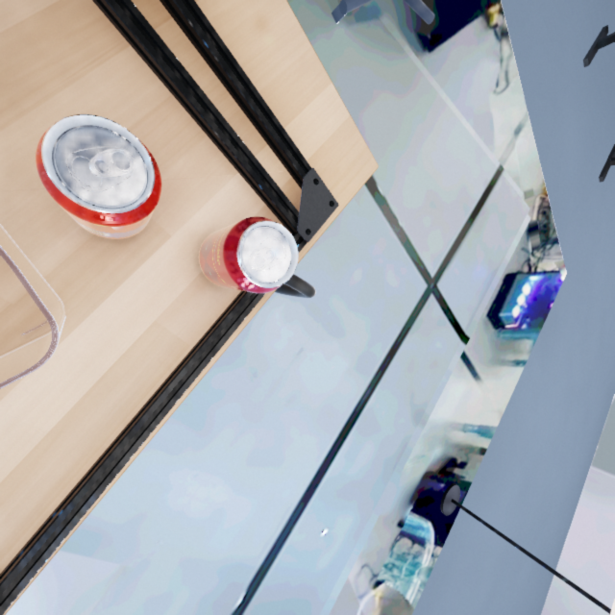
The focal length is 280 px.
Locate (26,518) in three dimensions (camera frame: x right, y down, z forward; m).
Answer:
(-0.260, 0.195, 0.261)

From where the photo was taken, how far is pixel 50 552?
25.8 centimetres

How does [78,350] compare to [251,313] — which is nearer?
[78,350]

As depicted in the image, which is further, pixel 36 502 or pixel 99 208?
pixel 36 502

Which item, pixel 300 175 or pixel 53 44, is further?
pixel 300 175

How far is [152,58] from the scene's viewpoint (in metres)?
0.259

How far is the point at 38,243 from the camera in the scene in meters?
0.246

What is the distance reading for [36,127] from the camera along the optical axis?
0.237 m

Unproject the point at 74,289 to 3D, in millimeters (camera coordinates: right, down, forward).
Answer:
(-216, -16, 262)

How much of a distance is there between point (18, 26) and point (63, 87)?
44mm

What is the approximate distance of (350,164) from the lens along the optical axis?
0.417 m

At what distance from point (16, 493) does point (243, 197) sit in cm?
36.3

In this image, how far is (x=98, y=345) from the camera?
27.6cm

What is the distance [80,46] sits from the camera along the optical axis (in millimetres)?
246

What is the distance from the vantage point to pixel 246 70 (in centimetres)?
32.3

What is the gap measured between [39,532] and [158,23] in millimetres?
496

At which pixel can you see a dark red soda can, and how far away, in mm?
(250, 259), 227 mm

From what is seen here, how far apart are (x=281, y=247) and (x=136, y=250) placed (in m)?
0.156
